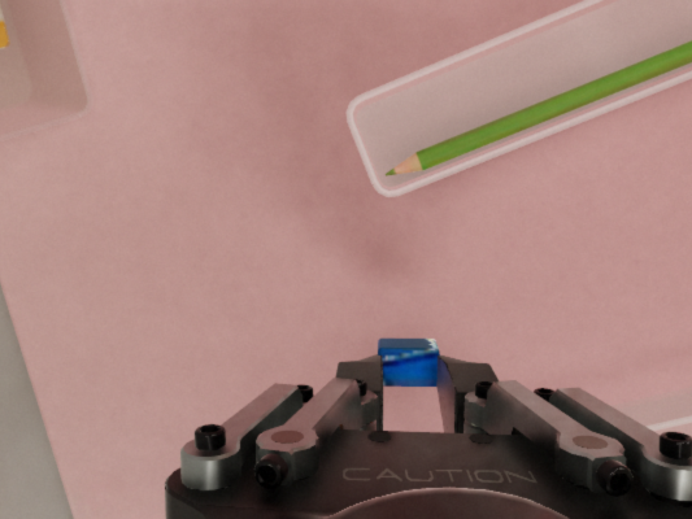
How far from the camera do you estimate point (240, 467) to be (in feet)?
0.39

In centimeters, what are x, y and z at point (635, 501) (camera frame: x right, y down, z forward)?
(4.7, 3.9, 11.2)

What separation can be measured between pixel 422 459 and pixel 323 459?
0.02 meters

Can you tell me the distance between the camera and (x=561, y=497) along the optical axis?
113 mm

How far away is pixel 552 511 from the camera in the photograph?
0.292 feet

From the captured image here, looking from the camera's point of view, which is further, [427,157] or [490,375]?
[427,157]

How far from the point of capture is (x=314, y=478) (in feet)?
0.39

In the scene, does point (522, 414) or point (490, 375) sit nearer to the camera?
point (522, 414)

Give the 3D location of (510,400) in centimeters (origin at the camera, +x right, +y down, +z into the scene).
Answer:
(3.4, 2.9, 14.2)

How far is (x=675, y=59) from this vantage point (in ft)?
0.81

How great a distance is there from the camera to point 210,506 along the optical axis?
0.11 metres

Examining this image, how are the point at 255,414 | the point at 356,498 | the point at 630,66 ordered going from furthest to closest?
the point at 630,66
the point at 255,414
the point at 356,498

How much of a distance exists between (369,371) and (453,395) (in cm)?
2.5

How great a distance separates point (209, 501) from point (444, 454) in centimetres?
4.4

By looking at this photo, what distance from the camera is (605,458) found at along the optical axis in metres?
0.11

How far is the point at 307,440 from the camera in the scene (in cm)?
11.9

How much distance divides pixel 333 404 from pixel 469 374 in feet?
0.20
